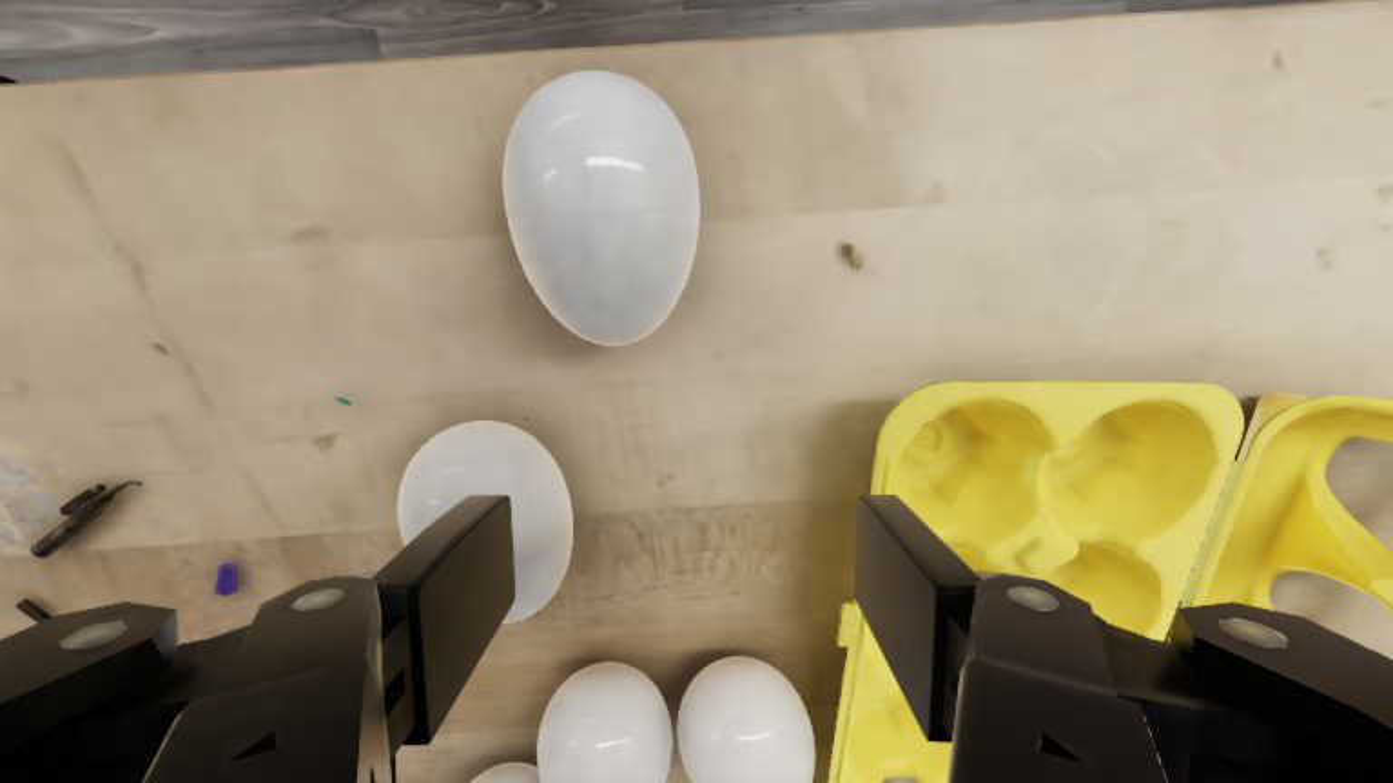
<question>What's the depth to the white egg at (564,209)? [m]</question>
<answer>I'd say 0.118 meters.</answer>
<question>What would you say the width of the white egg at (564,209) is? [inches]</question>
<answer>Looks like 1.7 inches.</answer>
